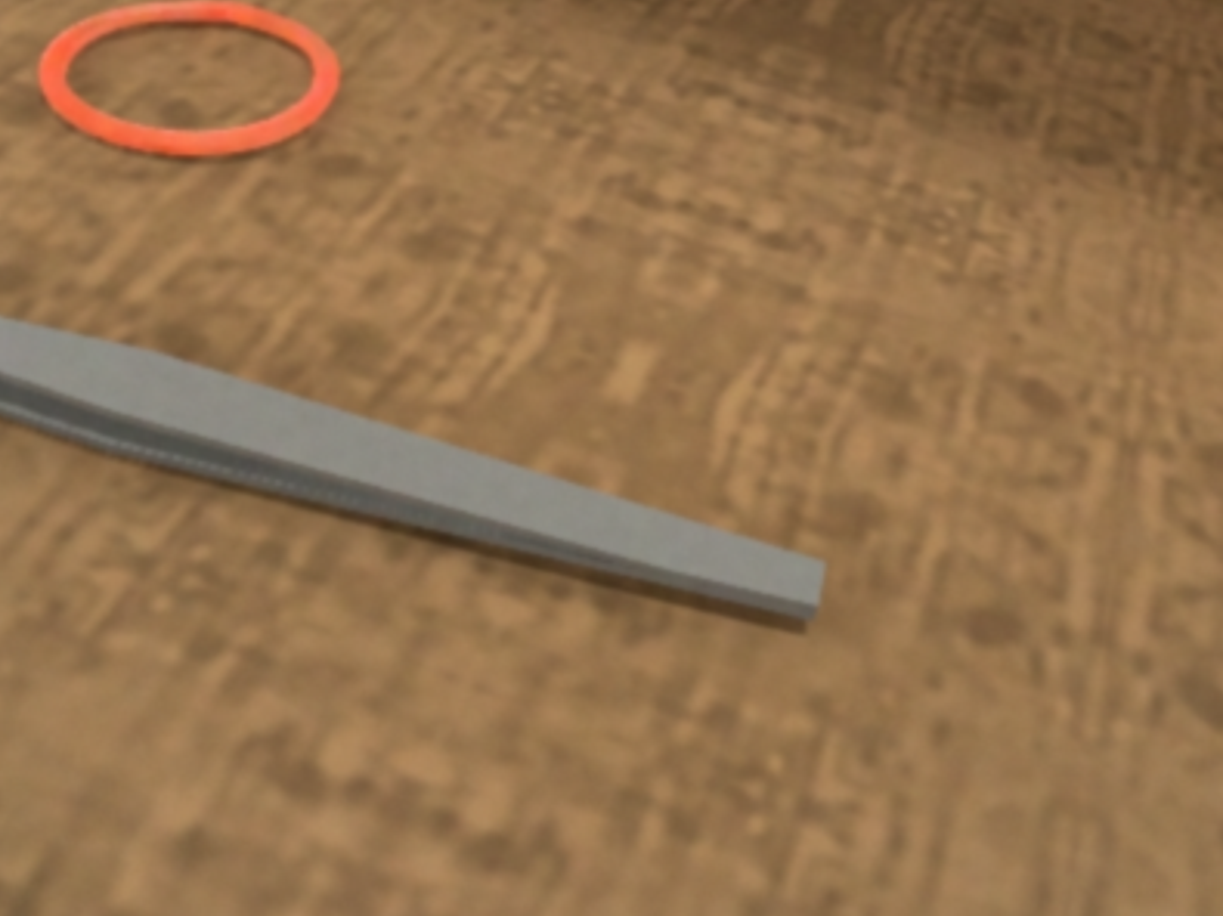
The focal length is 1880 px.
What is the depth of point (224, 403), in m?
0.166
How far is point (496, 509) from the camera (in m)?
0.162
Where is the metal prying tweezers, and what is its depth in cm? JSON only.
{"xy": [289, 440], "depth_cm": 16.4}
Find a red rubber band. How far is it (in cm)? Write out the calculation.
Position in the image: (323, 94)
Edges: (40, 77), (336, 77)
Span in pixels = 336 - 40 = 296 px
True span ≈ 3.3 cm
Distance = focal length × true span / span in pixels = 1880 × 3.3 / 296 = 21.0 cm
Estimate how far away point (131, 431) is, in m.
0.166
